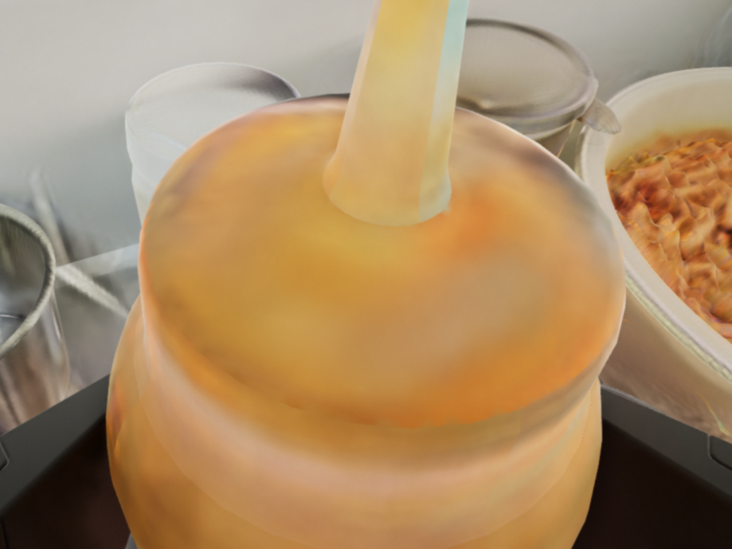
(1) how far sideways is the lidded jar at pixel (610, 123) from the tool tip
Solution: right 196 millimeters
(2) gripper pushed 130 millimeters where it points... still short of the lidded jar at pixel (610, 123)? (Y/N)
Solution: Y
(3) What is the vertical displacement of the lidded jar at pixel (610, 123) from the gripper axis in the end effector's frame?
Solution: up 11 millimeters
